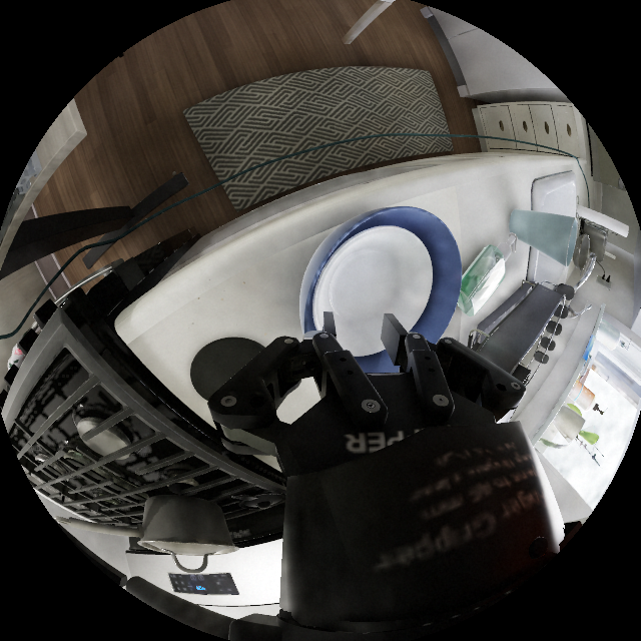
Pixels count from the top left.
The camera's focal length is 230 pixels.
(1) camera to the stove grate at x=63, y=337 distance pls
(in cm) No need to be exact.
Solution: 11
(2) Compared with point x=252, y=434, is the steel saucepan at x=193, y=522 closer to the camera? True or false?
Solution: False
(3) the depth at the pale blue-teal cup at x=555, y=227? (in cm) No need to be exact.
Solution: 20
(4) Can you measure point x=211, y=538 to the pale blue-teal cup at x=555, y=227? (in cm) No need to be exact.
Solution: 74
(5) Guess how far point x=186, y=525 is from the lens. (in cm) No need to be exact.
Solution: 22
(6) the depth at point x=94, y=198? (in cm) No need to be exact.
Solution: 58
